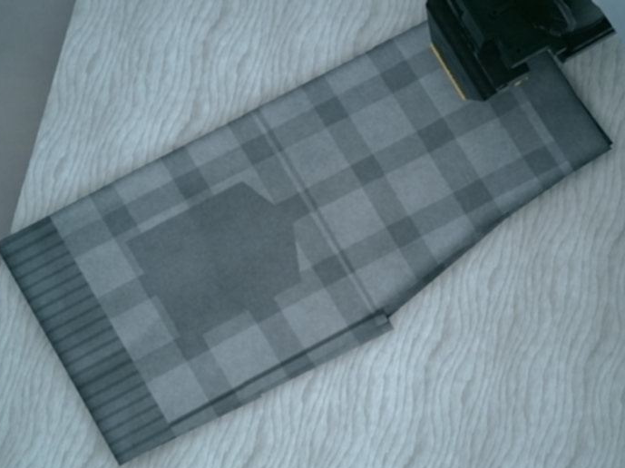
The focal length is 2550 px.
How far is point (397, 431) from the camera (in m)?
1.30
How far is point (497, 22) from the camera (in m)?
1.26
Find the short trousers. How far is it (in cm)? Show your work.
Location: (364, 225)
Opposite edges: (57, 356), (573, 90)
Size in pixels = sqrt((573 - 57)^2 + (356 - 90)^2) = 581 px
Real size ≈ 30.9 cm
Depth = focal length * real size / size in pixels = 2550 * 30.9 / 581 = 135.6 cm
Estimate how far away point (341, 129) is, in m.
1.36
